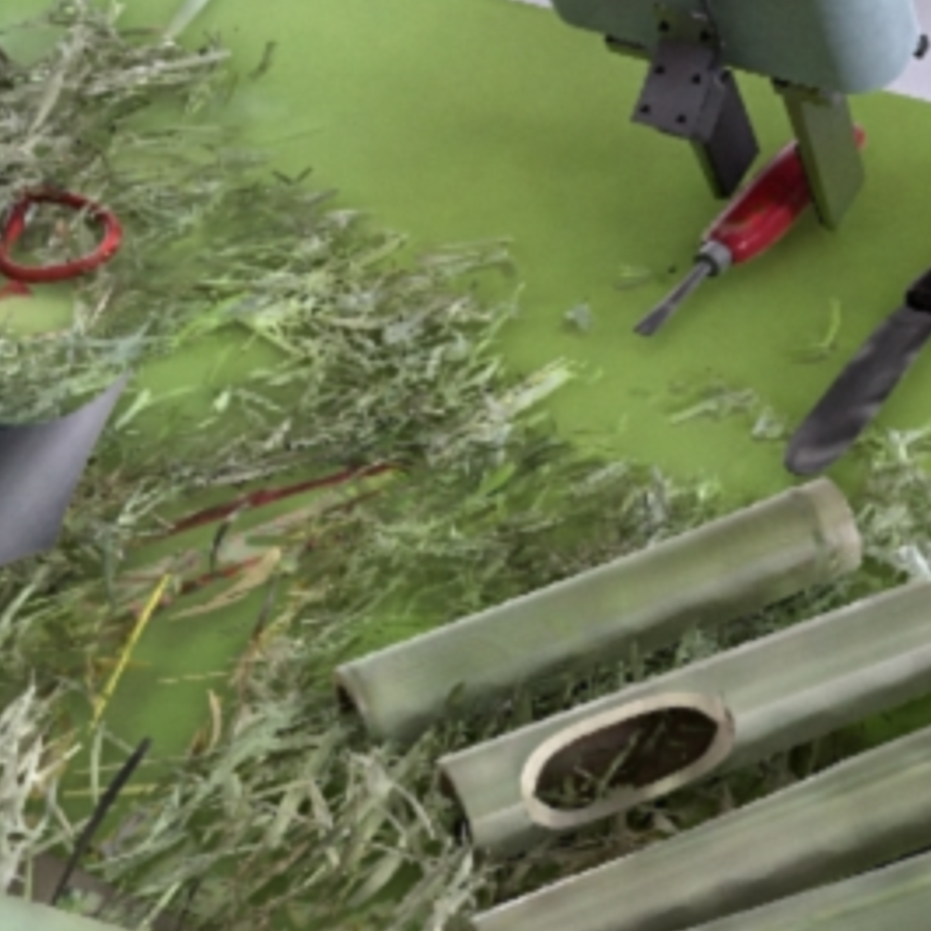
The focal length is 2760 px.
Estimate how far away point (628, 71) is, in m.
1.250
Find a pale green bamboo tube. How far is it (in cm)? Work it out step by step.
Pixel: (911, 628)
Edge pixels: (682, 665), (723, 773)
Size in pixels = √((723 - 682)² + (773 - 665)²) = 116 px
Physical size ≈ 3.5 cm
Depth = focal length · physical size / size in pixels = 2760 · 3.5 / 116 = 83.3 cm
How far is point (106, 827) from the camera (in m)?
0.868
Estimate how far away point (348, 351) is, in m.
1.074
